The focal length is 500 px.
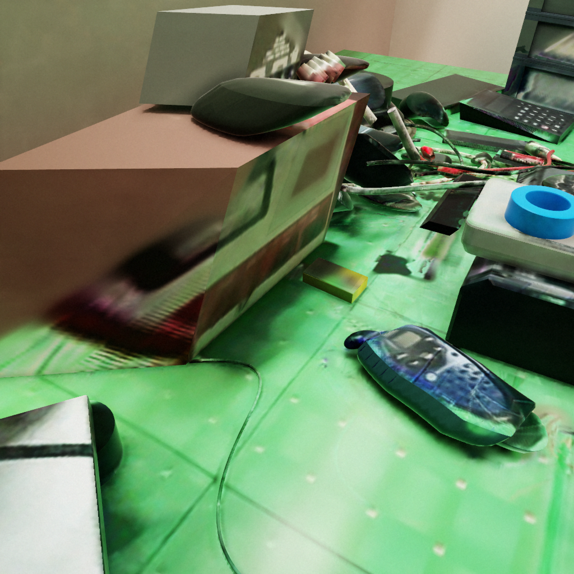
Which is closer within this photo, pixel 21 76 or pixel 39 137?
pixel 21 76

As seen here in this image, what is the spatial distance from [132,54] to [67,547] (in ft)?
2.48

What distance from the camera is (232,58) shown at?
15.27 inches

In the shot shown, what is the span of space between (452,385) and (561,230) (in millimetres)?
137

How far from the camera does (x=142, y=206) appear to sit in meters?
0.33

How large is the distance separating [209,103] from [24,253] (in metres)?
0.17

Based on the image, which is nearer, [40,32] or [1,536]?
[1,536]

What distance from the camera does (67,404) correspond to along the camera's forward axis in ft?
0.99

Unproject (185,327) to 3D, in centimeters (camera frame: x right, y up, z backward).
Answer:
(-7.6, -3.0, -37.3)

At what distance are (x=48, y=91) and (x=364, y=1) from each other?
1.09 metres

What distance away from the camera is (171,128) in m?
0.38

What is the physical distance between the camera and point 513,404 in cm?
32.5

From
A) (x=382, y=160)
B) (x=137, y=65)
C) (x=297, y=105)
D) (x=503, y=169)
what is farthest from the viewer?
(x=137, y=65)

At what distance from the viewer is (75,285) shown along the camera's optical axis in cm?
34.7

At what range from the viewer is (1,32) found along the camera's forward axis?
609 millimetres

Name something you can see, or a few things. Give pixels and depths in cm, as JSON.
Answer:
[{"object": "black calculator", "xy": [495, 115], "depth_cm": 81.2}, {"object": "grey plastic case", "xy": [523, 248], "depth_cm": 36.3}, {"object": "blue handheld radio", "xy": [451, 379], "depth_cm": 34.0}, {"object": "blue tape roll", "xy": [551, 207], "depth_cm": 38.2}, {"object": "grey box", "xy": [193, 62], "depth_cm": 39.0}]

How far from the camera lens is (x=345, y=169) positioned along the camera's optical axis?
49.4cm

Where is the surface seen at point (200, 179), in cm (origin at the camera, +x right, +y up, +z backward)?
(-5.6, 7.0, -32.4)
